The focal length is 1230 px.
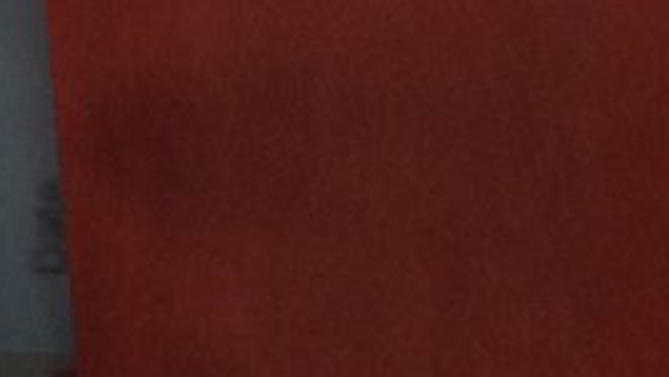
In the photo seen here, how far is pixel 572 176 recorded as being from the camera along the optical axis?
0.324ft

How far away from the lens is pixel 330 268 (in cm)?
9.8

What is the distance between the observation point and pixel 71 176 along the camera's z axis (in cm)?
10.1

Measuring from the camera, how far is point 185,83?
98 millimetres

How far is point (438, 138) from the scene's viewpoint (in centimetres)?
9.9

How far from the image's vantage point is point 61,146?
10.1cm

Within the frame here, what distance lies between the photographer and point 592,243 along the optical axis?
0.325 ft

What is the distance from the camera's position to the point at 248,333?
9.7 centimetres

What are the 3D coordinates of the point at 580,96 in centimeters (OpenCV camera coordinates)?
(2.0, -0.7, 9.9)

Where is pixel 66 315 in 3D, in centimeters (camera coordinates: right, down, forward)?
(-2.2, 1.1, 10.3)

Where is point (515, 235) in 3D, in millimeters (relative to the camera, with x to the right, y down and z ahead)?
(14, 4, 99)

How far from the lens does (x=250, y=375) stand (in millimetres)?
97
